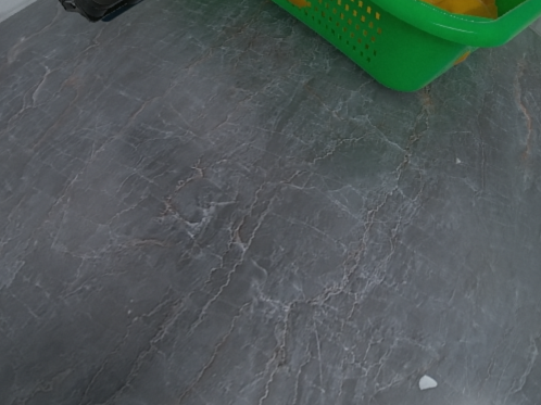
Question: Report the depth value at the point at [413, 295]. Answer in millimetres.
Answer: The point at [413, 295] sits about 239 millimetres away.

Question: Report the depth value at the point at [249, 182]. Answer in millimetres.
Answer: The point at [249, 182] sits about 261 millimetres away.

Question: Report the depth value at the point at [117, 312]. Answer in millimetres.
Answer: The point at [117, 312] sits about 215 millimetres away.

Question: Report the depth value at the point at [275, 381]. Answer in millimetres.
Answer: The point at [275, 381] sits about 208 millimetres away.

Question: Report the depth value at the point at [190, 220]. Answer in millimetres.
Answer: The point at [190, 220] sits about 245 millimetres away.

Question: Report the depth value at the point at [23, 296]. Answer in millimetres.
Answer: The point at [23, 296] sits about 211 millimetres away.

